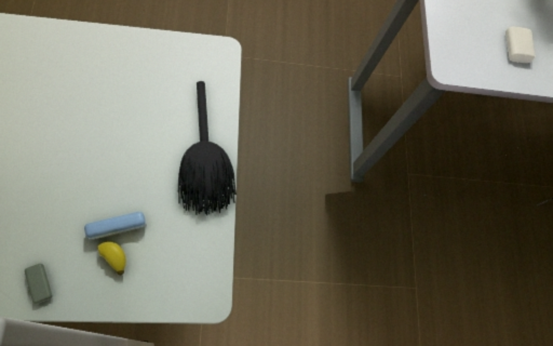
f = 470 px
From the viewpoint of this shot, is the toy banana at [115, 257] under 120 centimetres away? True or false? True
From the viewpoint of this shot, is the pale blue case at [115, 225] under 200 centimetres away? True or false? True
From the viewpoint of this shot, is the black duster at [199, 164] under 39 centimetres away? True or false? False
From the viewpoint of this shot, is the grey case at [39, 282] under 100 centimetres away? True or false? True
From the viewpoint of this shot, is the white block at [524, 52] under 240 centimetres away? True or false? True
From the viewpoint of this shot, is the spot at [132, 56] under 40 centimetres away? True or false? False
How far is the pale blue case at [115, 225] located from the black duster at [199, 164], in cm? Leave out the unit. 18.6
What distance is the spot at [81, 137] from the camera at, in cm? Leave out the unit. 90.9
